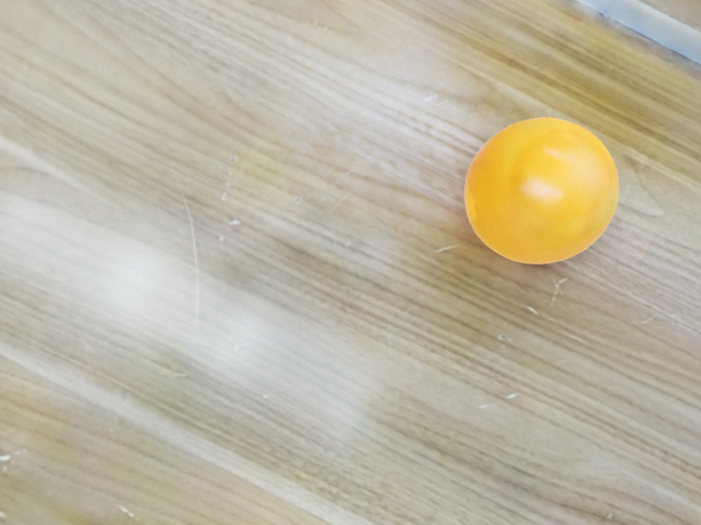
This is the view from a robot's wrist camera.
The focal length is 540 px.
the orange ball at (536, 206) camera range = 25.8 cm
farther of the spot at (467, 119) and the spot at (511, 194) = The spot at (467, 119)
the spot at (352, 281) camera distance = 32.3 cm
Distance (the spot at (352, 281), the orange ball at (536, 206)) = 11.5 cm
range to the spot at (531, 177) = 25.7 cm
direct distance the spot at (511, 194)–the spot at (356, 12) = 15.6 cm
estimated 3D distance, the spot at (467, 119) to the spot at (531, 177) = 9.0 cm
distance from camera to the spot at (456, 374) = 32.5 cm
